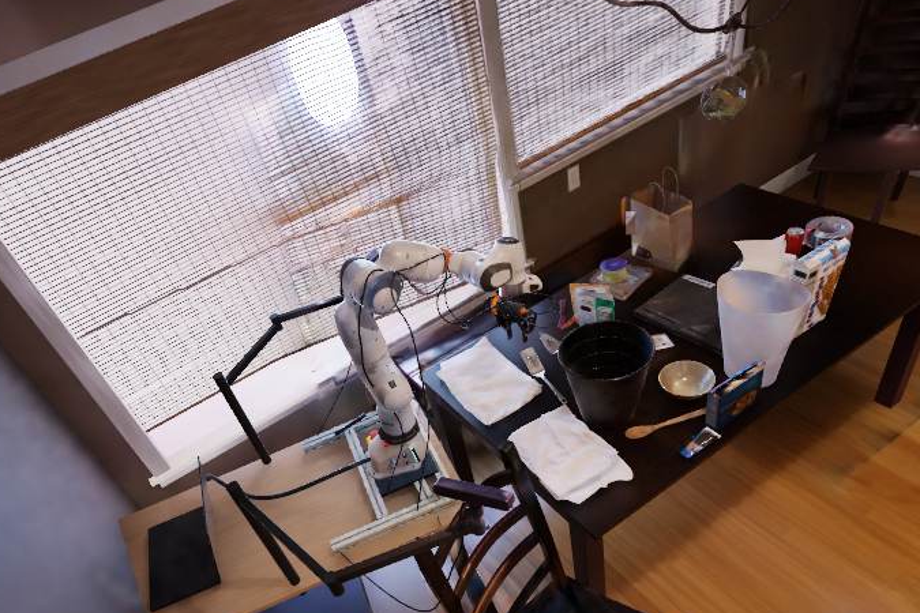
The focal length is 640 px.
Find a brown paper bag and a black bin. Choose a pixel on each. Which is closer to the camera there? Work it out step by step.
Brown paper bag: pixel (654, 214), depth: about 243.0 cm
Black bin: pixel (594, 373), depth: about 212.7 cm
Depths: 212.7 < 243.0
Closer to the camera: black bin
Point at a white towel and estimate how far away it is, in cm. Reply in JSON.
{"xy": [500, 391], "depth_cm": 228.3}
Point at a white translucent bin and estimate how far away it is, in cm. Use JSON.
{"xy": [768, 331], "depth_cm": 185.0}
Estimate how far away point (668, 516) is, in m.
2.623
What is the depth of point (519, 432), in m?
2.104
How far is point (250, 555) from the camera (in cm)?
205.9
